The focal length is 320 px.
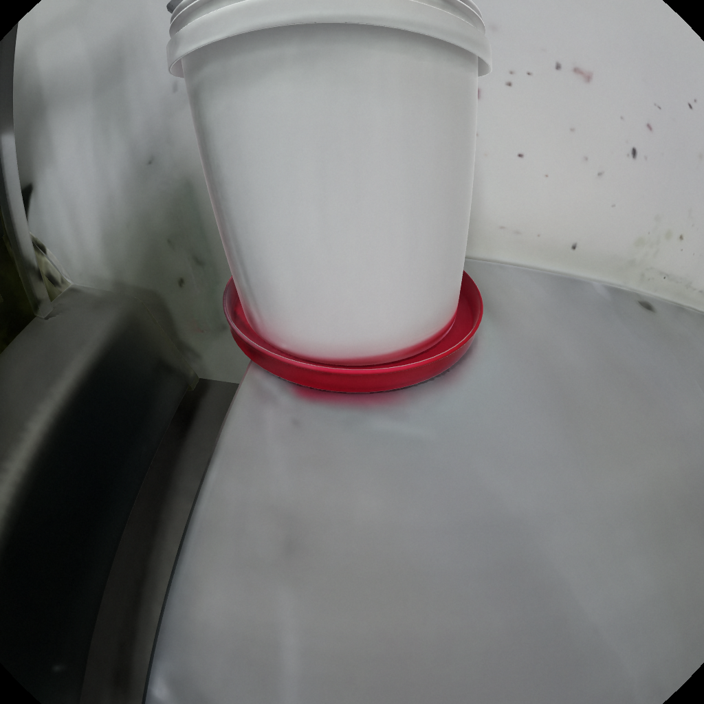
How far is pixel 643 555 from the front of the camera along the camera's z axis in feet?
0.295

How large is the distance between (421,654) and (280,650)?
50 mm

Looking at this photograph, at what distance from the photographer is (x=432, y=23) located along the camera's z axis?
7.0cm

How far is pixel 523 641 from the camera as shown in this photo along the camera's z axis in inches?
2.98

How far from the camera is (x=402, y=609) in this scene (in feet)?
0.300

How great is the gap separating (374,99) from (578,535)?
20.1cm

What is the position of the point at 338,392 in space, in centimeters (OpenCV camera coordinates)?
(-0.7, 2.1, 17.1)

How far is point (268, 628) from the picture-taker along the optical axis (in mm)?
84

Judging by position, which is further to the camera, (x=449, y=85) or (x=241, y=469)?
(x=241, y=469)

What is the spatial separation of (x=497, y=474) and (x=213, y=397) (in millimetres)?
412

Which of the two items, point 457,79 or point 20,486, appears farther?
point 20,486

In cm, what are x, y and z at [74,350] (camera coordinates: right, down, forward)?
(-28.1, -0.2, 24.3)

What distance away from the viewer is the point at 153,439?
0.333 m

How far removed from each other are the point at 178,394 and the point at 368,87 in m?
0.415

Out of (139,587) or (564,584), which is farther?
(139,587)

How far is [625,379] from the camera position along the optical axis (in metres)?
0.181

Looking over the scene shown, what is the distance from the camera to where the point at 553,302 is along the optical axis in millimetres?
253
